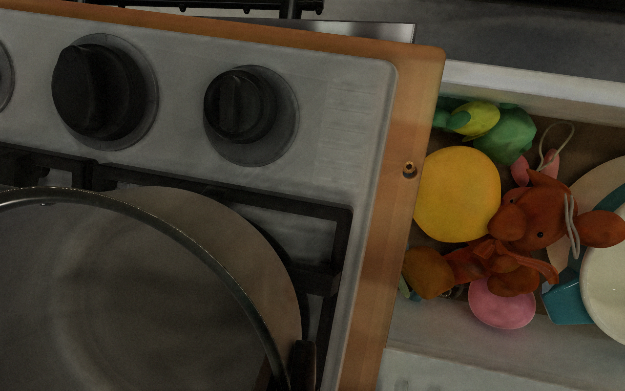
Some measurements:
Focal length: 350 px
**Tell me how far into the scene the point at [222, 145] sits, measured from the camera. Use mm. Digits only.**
179

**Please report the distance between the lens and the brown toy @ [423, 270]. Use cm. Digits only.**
24.3

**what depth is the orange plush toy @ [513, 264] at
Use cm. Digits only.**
21.1

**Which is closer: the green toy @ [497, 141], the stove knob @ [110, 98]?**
stove knob

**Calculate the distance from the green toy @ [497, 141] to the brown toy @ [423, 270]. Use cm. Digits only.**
9.6

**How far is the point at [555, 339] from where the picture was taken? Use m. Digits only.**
0.247

